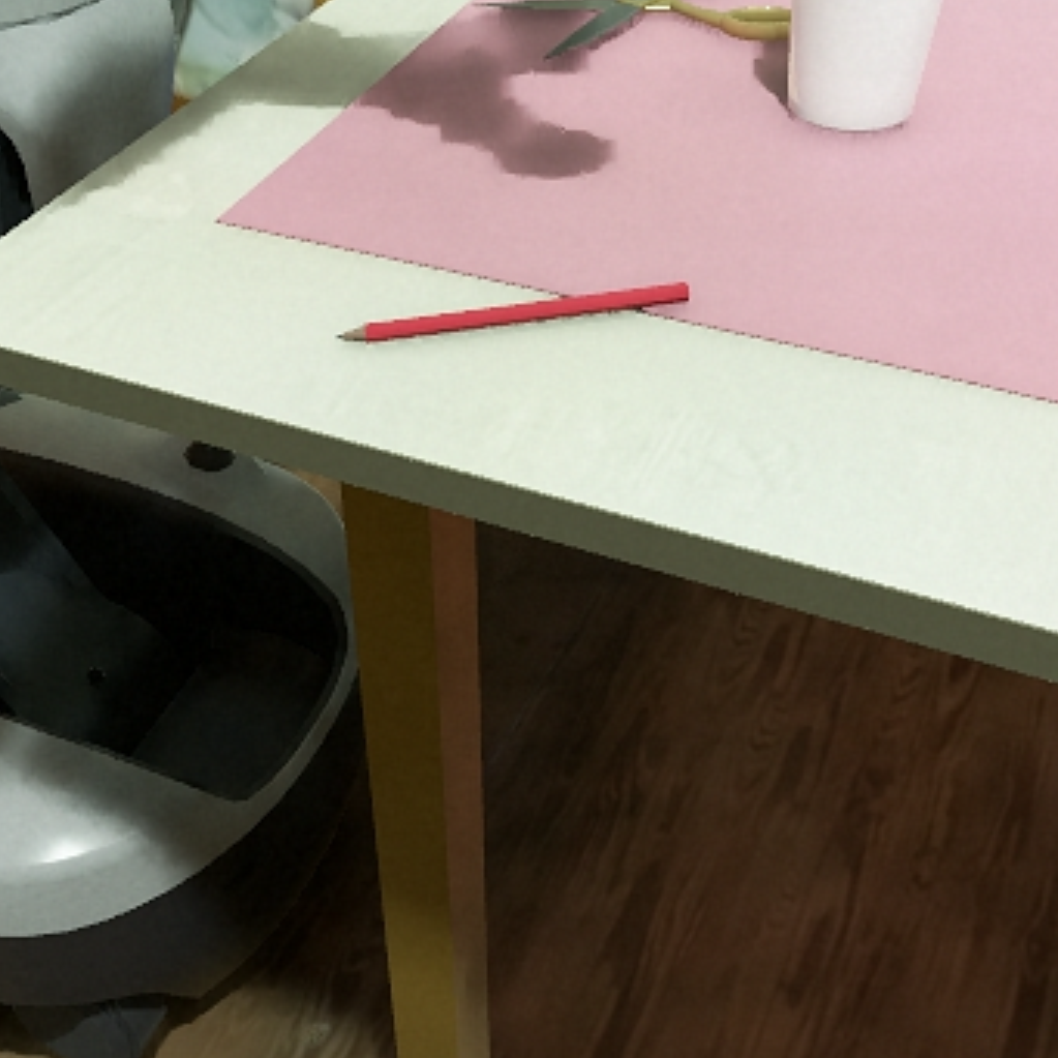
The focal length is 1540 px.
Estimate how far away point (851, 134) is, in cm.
79.5
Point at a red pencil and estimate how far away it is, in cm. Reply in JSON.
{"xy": [544, 311], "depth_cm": 67.2}
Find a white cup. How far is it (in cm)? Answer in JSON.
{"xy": [842, 63], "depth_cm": 76.8}
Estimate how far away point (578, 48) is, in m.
0.890
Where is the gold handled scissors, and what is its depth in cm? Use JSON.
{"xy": [761, 17], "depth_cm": 89.8}
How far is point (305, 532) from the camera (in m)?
1.475
